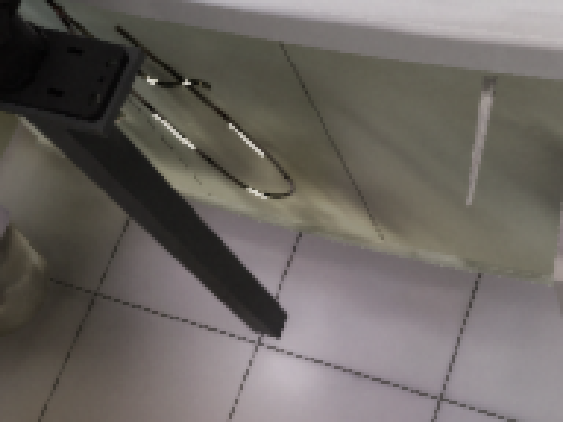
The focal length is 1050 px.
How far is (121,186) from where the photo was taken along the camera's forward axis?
1082 millimetres

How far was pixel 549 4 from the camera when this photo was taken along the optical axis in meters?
0.81

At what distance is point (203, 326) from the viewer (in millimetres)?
1644

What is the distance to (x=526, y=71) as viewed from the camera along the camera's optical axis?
32.99 inches

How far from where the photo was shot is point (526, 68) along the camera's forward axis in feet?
2.73

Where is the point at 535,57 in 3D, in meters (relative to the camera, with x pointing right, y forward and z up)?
(0.201, 0.813, 0.122)

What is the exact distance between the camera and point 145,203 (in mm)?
1129

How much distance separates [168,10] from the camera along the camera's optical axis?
37.09 inches

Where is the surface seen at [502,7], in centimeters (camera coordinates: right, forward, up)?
(17.7, 82.2, 16.3)

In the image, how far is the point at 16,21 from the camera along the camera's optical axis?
2.813ft

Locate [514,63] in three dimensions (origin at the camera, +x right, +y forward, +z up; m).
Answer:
(0.188, 0.830, 0.120)

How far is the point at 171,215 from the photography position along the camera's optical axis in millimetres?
1189
